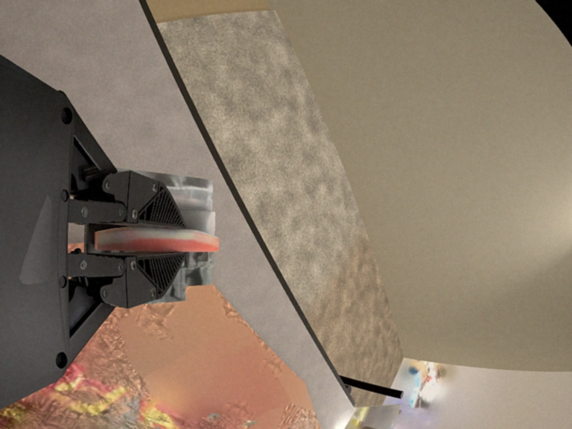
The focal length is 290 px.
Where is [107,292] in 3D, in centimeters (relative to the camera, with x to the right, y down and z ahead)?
(-7.3, 3.2, 10.3)

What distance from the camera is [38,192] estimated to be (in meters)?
0.056

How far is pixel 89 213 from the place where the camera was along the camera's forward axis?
0.310 ft

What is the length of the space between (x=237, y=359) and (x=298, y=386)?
0.592ft

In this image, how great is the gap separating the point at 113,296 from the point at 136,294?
0.063ft

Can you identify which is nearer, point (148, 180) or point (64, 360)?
point (64, 360)

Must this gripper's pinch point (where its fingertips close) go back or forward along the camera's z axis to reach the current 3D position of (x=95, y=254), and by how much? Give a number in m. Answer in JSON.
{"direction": "back", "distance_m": 0.071}

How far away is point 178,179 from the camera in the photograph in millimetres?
220

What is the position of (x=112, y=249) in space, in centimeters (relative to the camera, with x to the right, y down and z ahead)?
(-10.5, 2.1, 15.6)

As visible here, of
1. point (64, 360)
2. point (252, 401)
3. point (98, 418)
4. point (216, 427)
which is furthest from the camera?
point (252, 401)

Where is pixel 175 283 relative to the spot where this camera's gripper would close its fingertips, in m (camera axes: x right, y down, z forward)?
(-0.005, 0.036, 0.021)

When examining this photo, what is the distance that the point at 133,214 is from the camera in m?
0.125

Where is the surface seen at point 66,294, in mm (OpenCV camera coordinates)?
(-62, 23, 65)

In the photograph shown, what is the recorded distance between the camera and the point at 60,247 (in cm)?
6.4

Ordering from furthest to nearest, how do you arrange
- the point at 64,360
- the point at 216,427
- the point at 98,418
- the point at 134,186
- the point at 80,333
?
the point at 216,427 > the point at 98,418 > the point at 134,186 > the point at 80,333 > the point at 64,360

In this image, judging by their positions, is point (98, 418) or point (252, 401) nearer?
point (98, 418)

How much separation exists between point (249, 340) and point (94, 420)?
0.883 feet

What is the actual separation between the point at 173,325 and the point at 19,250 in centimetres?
33.9

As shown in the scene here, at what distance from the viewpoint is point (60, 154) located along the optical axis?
63mm

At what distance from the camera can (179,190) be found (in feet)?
0.723

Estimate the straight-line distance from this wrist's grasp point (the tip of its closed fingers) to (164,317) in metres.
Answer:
0.200

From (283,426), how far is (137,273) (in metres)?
0.532

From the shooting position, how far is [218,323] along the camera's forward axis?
0.402 meters

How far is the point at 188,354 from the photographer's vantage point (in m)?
0.360

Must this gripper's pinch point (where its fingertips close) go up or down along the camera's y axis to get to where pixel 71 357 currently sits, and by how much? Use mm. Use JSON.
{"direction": "down", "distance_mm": 36}
